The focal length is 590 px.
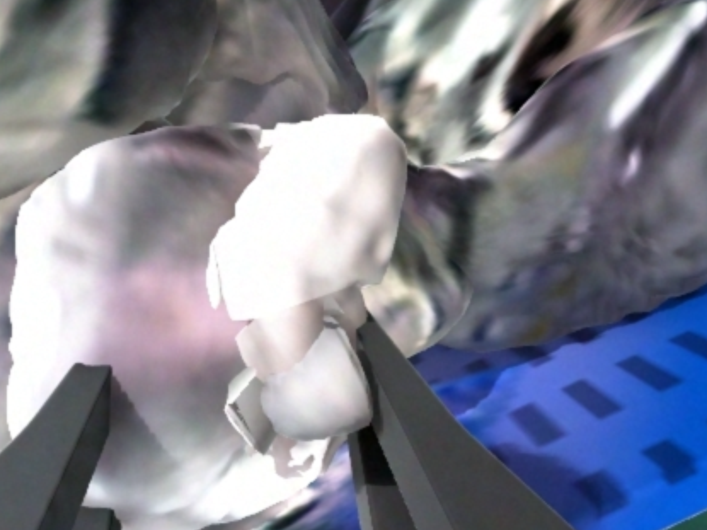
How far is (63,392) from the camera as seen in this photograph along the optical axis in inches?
3.11

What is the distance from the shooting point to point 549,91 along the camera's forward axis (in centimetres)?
28.2

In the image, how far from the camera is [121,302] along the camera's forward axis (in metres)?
0.087

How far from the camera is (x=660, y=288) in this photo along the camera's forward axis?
1.013 ft

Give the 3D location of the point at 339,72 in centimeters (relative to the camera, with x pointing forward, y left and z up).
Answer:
(23.5, 0.7, 8.0)

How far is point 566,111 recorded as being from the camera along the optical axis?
0.273 m

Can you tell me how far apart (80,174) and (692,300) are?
0.303 meters

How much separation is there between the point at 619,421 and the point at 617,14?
0.547 feet

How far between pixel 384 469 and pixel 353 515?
0.176 meters

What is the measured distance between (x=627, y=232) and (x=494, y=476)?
0.227 m

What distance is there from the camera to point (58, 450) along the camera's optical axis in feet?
0.229

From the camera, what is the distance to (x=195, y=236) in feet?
0.317

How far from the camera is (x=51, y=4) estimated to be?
0.477 feet

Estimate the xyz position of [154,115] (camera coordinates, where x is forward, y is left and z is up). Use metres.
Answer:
(0.186, 0.069, 0.051)

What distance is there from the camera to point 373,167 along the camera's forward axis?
96 mm

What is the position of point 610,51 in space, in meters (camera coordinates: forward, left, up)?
(0.270, -0.109, 0.096)

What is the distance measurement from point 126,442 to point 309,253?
0.038 meters
